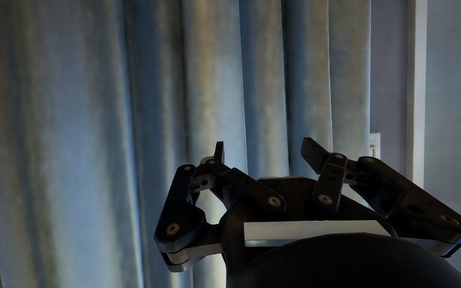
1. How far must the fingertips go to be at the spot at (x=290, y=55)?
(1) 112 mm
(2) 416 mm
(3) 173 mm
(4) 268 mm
(4) 268 mm
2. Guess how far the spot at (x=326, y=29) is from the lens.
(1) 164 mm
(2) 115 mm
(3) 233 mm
(3) 233 mm
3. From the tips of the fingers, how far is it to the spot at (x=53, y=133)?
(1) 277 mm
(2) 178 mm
(1) 277 mm
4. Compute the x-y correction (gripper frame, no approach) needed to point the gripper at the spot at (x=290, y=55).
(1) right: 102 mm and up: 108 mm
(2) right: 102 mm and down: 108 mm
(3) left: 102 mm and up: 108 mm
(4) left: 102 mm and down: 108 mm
(1) right: 102 mm and up: 108 mm
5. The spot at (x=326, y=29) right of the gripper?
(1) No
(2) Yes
(2) Yes
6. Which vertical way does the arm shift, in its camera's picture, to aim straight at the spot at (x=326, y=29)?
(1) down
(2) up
(2) up
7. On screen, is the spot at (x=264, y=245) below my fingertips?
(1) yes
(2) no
(1) yes
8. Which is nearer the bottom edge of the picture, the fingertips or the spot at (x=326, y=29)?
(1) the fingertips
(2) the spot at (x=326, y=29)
(1) the fingertips
